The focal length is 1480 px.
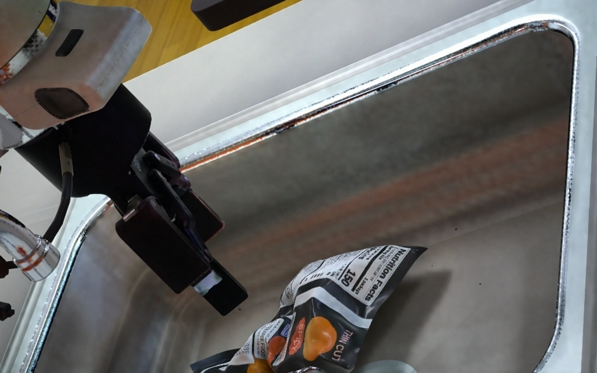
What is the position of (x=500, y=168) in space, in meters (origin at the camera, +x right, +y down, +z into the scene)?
(0.138, -0.012, 1.008)

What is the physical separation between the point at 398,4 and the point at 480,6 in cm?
8.4

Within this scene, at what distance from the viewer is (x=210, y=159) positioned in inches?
42.11

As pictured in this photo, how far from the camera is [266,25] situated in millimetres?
1149

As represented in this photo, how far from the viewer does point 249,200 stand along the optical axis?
3.580ft

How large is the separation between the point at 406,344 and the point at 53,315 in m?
0.260

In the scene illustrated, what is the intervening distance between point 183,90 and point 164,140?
0.185 feet

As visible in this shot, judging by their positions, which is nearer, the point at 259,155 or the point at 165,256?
the point at 165,256

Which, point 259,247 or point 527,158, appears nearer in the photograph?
point 527,158

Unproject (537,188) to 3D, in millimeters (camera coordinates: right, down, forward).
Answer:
(160, 1, 991)

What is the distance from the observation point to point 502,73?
963 millimetres

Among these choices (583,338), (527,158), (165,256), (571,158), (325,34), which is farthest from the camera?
(325,34)

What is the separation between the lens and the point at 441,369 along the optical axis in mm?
939

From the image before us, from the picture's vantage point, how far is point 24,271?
0.723 meters

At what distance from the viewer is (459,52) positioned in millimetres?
958

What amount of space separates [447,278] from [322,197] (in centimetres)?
12.8

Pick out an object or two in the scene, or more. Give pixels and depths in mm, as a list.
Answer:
- faucet spout (38, 261): 720 mm

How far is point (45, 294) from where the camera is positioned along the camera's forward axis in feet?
3.519
